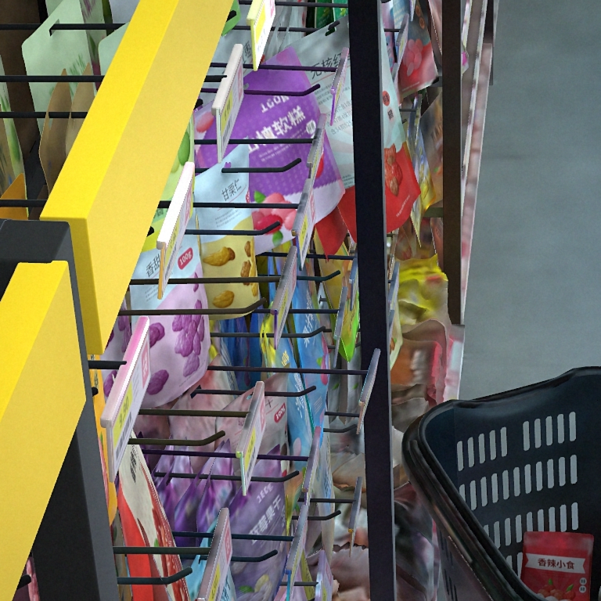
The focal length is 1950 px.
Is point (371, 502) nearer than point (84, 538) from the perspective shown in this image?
No

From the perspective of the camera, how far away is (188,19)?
99.9 cm

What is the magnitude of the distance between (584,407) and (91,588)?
7.062ft

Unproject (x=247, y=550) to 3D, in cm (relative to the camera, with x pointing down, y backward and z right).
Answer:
(26.6, -207.8, -5.6)

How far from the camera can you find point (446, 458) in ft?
9.526

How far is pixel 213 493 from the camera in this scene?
6.833 feet

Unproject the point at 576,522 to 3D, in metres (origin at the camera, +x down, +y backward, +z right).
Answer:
(0.377, -3.322, 0.469)

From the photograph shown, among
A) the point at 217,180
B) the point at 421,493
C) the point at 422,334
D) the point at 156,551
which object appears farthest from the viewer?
the point at 422,334

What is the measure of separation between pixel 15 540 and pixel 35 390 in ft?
0.188

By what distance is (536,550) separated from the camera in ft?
9.903

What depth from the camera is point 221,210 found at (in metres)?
2.021

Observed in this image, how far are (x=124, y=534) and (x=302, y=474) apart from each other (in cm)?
75.7

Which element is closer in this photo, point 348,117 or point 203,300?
point 203,300

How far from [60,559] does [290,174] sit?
1.375 meters

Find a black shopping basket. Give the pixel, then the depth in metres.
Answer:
[480, 580], 2.597 metres

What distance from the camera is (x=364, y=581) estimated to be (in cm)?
289.9

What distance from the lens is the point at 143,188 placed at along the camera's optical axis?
0.905 meters

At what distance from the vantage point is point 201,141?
2000mm
